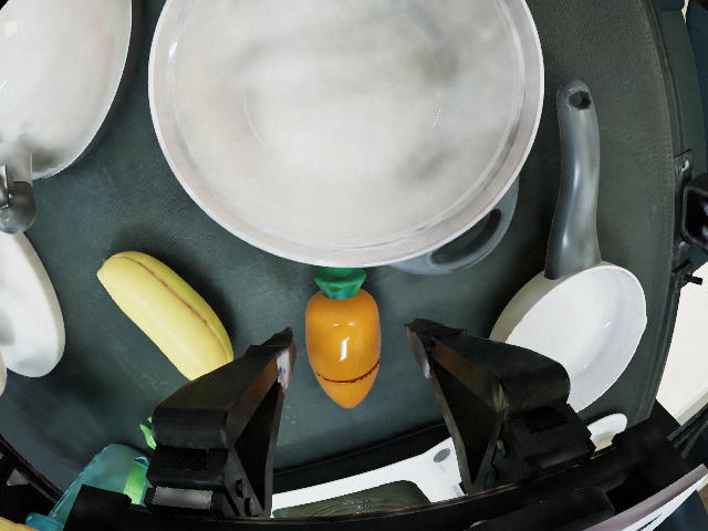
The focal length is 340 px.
If the gripper were to line up with the white pan @ <604, 305>, would it shift left or right? Answer: right
Q: in the tool frame, how should the end effector translate to align with the surface at <128, 256>? Answer in metres. Answer: left 0.104 m, then up 0.037 m
How far past the fingertips, in the pointing direction, is the white pan @ <604, 305>? Answer in metres. Answer: roughly 0.019 m
Which way is the surface at <351, 31> from the hand, and how far along each of the hand's axes? Answer in metres. Answer: right 0.003 m, then up 0.128 m, then forward 0.022 m
Suppose you drive the end effector forward by 0.05 m. Would you still come up short of the surface at <662, 117>? Answer: nope
